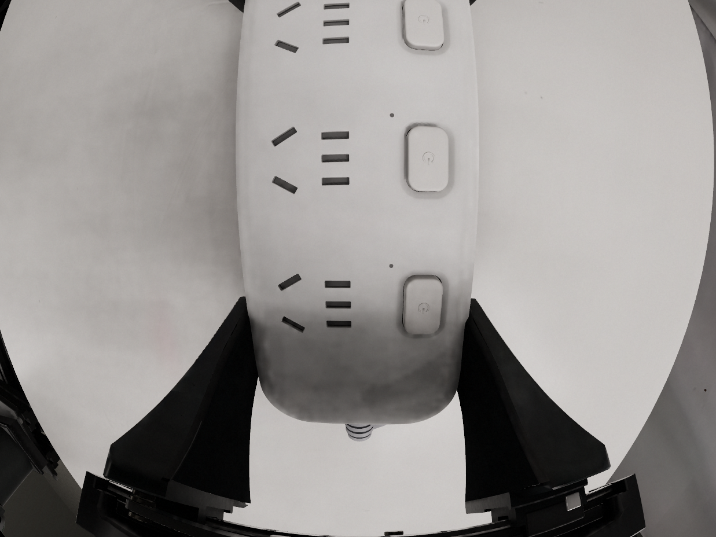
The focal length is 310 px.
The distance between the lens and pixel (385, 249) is 85 mm.
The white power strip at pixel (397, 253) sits 85 mm from the camera.
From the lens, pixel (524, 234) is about 146 mm away.
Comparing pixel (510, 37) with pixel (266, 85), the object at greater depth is pixel (510, 37).
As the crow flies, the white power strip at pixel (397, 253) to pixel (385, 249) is 4 mm.
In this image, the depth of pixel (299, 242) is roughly 86 mm.
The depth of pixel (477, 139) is 79 mm.
